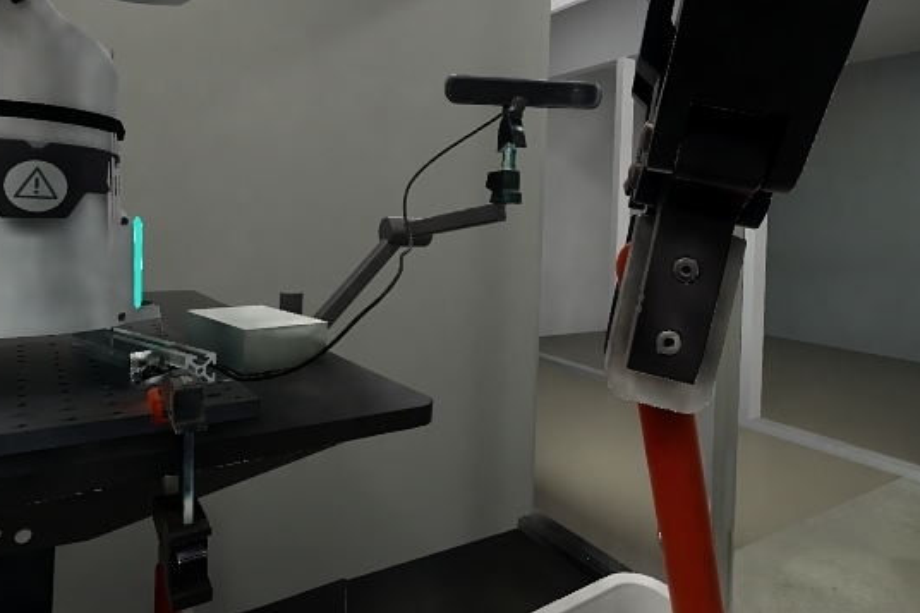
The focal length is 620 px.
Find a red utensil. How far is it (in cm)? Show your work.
Pixel: (682, 519)
Endpoints: (657, 518), (710, 510)
Apparent span = √((710 − 657)² + (518 − 510)²) = 54 px
Real span ≈ 1.1 cm
Distance from the camera = focal length × real span / apparent span = 620 × 1.1 / 54 = 12.6 cm
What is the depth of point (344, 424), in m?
0.460
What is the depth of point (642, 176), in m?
0.119
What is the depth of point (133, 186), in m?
1.475
